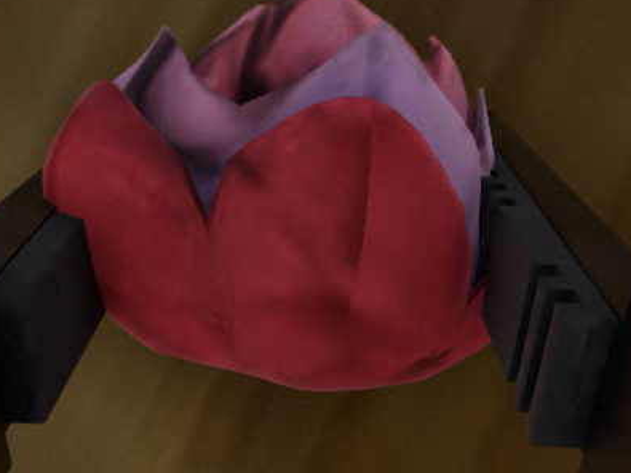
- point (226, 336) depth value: 63 mm
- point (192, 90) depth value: 63 mm
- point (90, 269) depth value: 61 mm
